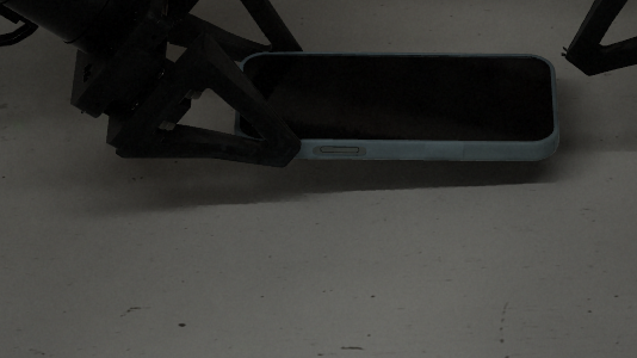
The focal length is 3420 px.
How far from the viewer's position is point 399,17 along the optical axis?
5.614 ft

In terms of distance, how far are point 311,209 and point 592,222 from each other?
0.13 m

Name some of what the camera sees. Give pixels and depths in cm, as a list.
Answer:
- smartphone [396, 91]: 159.8 cm
- phone case [435, 147]: 156.3 cm

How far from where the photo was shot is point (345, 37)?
5.591 ft

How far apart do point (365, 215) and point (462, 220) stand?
46mm

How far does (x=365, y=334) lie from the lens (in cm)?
153.1

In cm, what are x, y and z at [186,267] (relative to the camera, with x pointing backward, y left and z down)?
(-158.4, 6.1, 4.1)

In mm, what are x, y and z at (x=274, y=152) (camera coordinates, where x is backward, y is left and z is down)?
(-1559, 20, -12)

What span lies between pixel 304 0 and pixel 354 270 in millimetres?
214

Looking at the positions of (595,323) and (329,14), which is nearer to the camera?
(595,323)

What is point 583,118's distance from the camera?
1629mm

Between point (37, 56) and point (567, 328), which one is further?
point (37, 56)

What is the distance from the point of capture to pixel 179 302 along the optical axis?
1.57 metres

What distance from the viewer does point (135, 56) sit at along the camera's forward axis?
4.993 ft

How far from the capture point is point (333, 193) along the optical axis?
5.285 ft

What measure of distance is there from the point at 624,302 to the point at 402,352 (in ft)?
0.33

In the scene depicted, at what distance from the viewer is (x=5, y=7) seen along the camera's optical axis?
1559mm
